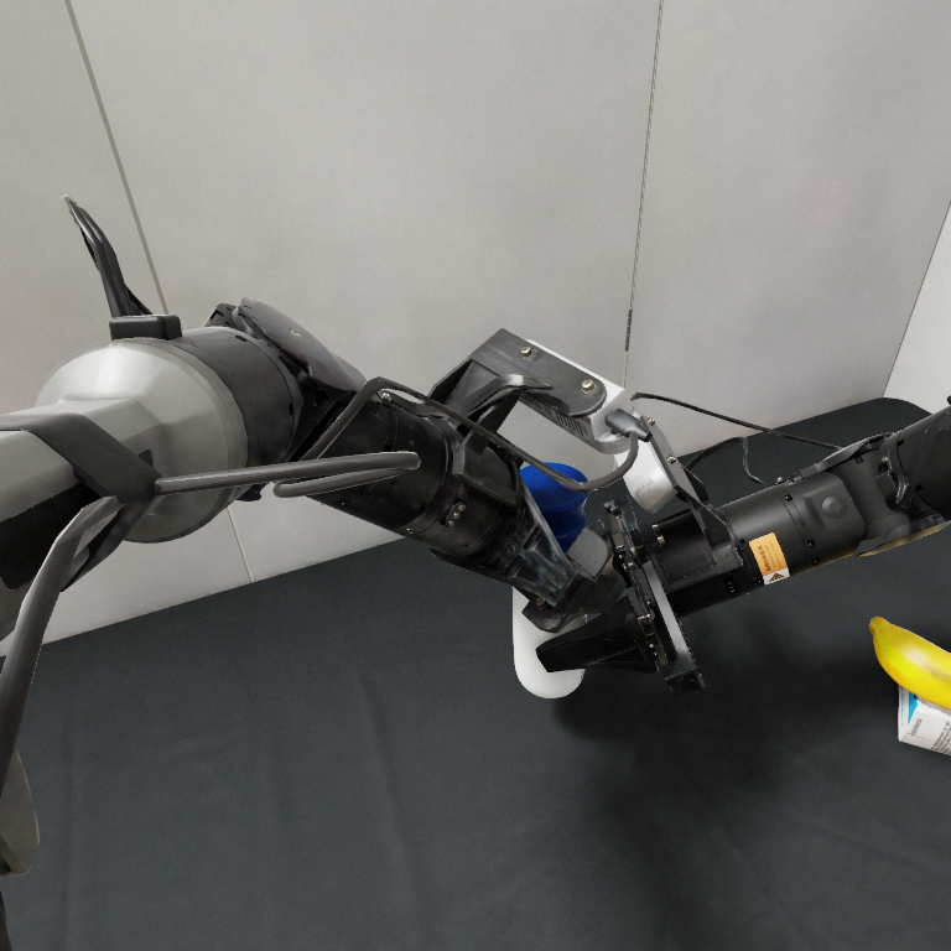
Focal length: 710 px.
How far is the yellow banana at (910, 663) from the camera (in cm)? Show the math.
True size: about 3.6 cm
Endpoints: (899, 684), (924, 639)
Size in the image = sqrt((924 - 899)^2 + (684 - 639)^2) = 51 px
Distance = focal length * true size / size in the image = 710 * 3.6 / 51 = 50.1 cm
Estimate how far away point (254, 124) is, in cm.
47.9
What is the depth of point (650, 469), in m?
0.416
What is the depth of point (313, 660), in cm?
60.2
